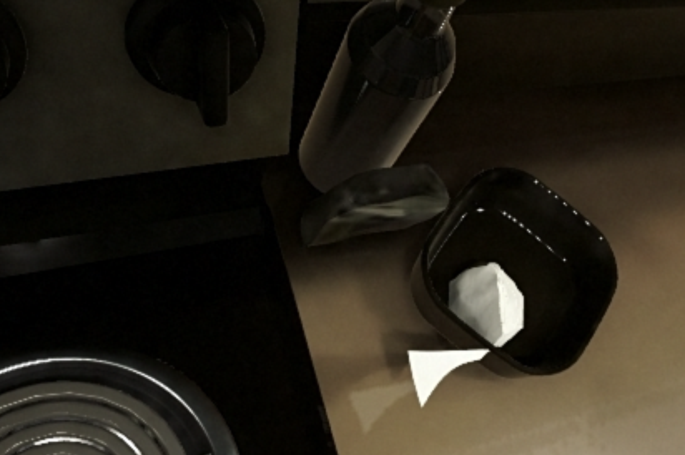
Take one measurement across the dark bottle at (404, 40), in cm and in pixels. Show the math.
Actual size ≈ 6.0 cm
Edge pixels: (353, 18), (455, 62)
Size in the image = sqrt((455 - 353)^2 + (62 - 18)^2) = 111 px
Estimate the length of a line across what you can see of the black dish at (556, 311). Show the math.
Actual size ≈ 13.3 cm
Edge pixels: (438, 220), (593, 333)
Size in the image = sqrt((593 - 438)^2 + (333 - 220)^2) = 192 px
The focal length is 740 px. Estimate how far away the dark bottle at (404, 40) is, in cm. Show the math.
Depth = focal length * actual size / size in the image = 740 * 6.0 / 111 = 40.0 cm
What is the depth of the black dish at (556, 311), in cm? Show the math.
Depth = focal length * actual size / size in the image = 740 * 13.3 / 192 = 51.3 cm
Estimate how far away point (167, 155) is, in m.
0.35
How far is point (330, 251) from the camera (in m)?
0.52
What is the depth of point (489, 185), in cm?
54.2
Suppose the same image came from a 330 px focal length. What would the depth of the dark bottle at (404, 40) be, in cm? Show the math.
Depth = focal length * actual size / size in the image = 330 * 6.0 / 111 = 17.8 cm
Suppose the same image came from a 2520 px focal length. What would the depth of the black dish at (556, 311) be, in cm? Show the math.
Depth = focal length * actual size / size in the image = 2520 * 13.3 / 192 = 174.6 cm
